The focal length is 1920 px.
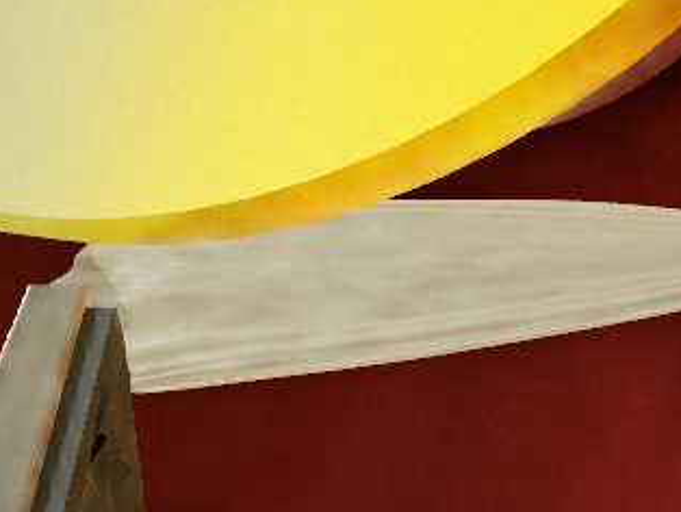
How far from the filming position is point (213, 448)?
240 mm

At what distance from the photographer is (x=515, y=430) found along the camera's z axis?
0.224 metres

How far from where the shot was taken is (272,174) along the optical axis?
0.547ft

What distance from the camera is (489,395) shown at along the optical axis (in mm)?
226

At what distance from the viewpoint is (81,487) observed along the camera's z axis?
0.119m

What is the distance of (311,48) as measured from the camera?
6.56 inches

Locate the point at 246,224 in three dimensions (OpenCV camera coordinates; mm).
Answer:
(-8, -3, 171)

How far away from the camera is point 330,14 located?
0.546 feet

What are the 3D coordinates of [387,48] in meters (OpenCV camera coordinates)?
(0.004, -0.018, 0.164)

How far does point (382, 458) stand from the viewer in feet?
0.755

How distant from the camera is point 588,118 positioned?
225mm
